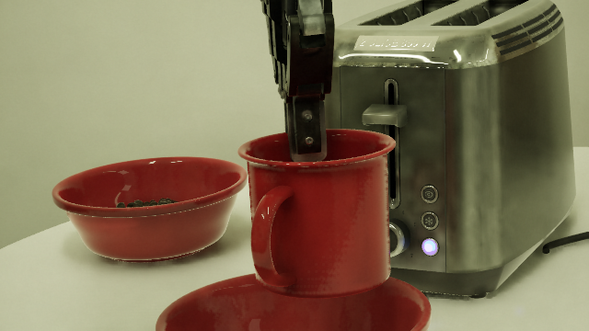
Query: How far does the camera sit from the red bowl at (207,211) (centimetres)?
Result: 106.3 cm
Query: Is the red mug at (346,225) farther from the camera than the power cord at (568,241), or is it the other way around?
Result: The power cord
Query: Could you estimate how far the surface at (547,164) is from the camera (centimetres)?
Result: 100.0 cm
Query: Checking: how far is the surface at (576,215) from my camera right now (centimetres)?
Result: 112.6 cm
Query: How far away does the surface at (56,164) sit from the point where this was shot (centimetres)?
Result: 140.3 cm
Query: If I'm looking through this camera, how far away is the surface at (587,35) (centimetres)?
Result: 145.2 cm
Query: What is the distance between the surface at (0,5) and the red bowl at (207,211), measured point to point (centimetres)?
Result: 42.4 cm
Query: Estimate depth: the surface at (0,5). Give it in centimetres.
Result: 135.6 cm
